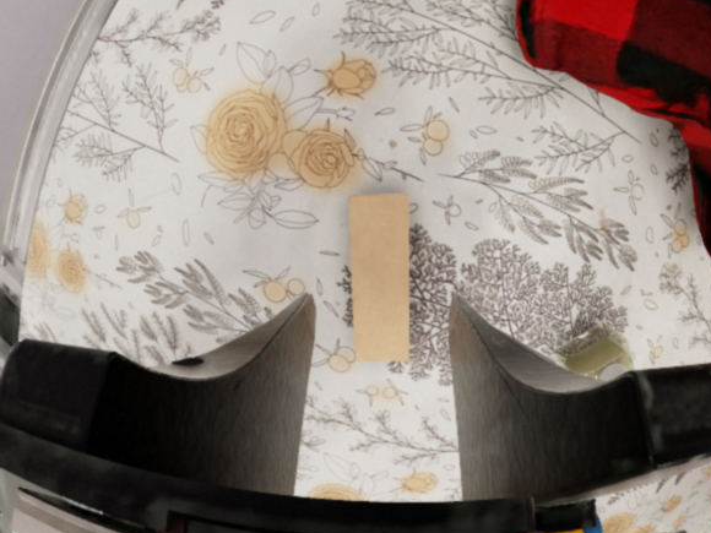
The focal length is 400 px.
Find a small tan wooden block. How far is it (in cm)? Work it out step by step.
Pixel: (380, 325)
Opposite edges: (378, 193), (378, 361)
Apparent size = 361 − 193 = 168 px
Physical size ≈ 7.5 cm
Depth = focal length × physical size ÷ apparent size = 400 × 7.5 ÷ 168 = 17.9 cm
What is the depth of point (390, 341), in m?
0.18
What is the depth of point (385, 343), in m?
0.18
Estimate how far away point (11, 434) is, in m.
0.03
